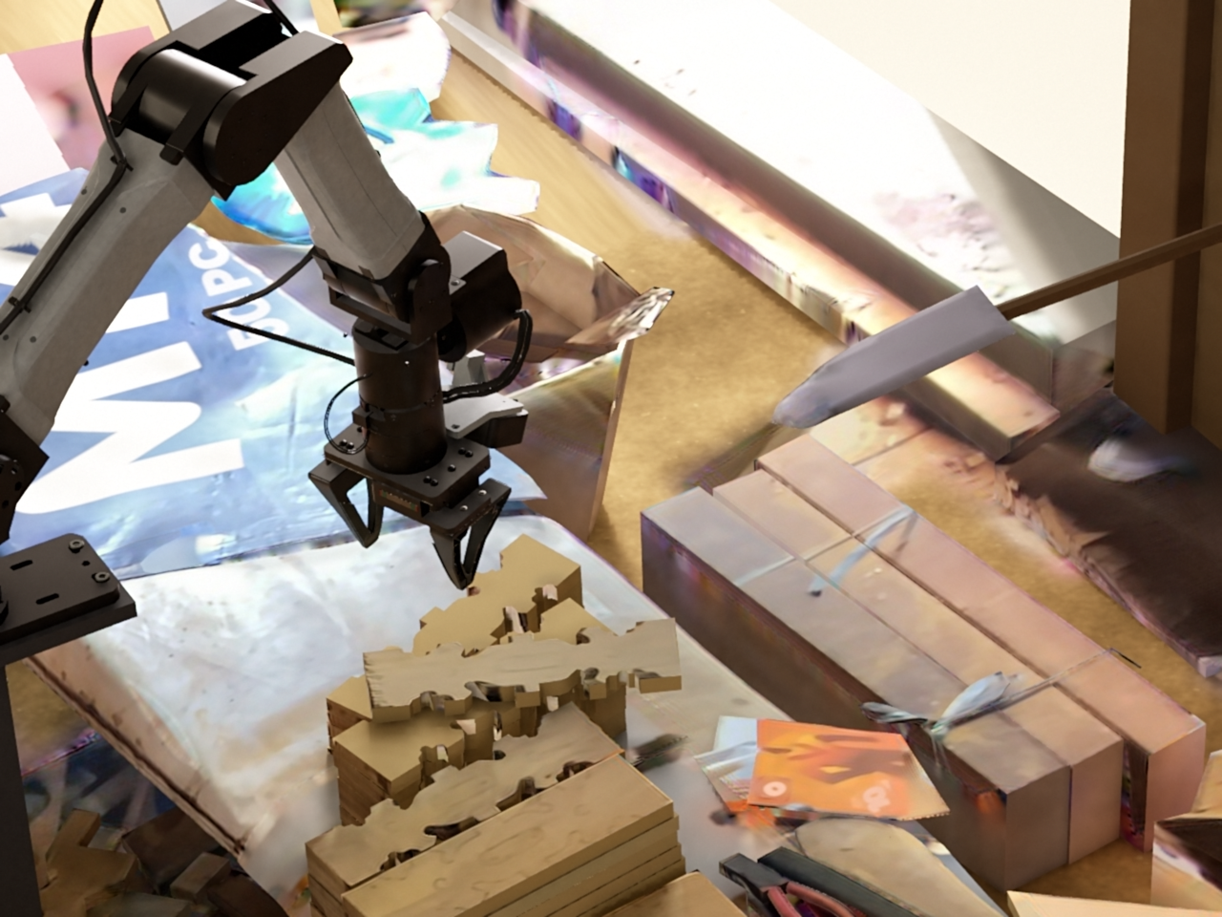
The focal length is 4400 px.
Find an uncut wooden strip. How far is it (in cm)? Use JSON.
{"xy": [477, 879], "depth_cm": 297.9}
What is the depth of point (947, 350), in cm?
351.6
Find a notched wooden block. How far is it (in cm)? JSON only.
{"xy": [379, 759], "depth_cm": 307.9}
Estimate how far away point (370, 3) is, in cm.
427.5
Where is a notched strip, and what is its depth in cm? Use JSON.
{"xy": [599, 661], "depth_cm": 313.8}
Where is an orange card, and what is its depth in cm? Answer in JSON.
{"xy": [871, 769], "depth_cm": 319.2}
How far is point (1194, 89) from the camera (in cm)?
368.2
